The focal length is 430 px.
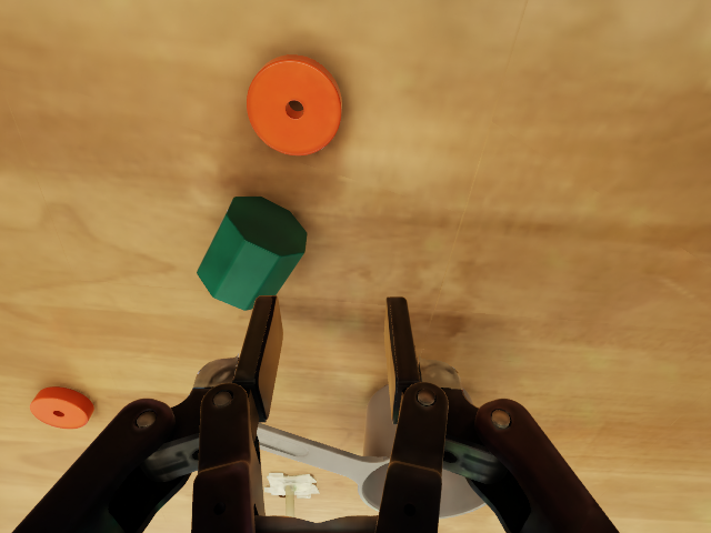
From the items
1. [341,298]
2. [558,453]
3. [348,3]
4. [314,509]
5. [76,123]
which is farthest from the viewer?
[314,509]

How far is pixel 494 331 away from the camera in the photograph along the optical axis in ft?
0.853

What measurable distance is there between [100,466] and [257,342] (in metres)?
0.049

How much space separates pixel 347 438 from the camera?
0.333 metres

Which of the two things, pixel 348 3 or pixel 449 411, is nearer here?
pixel 449 411

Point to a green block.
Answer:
(248,250)

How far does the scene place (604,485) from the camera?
0.378 meters

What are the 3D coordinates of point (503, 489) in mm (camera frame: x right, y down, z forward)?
(40, 60, 116)

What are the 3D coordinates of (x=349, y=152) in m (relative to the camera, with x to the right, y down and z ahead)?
(-0.003, -0.051, 0.191)

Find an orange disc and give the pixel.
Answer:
[290, 134]

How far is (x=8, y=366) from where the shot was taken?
0.282 metres

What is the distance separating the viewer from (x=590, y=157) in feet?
0.629

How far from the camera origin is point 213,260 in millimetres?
188

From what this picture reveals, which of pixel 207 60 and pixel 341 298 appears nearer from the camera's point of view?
pixel 207 60

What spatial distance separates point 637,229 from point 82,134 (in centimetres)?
26.4

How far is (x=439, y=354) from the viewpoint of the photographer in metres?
0.273

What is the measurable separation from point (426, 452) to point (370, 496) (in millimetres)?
202

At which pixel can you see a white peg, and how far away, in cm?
(300, 484), 37.2 cm

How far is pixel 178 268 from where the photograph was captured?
9.10 inches

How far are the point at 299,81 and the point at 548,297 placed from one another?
6.94 inches
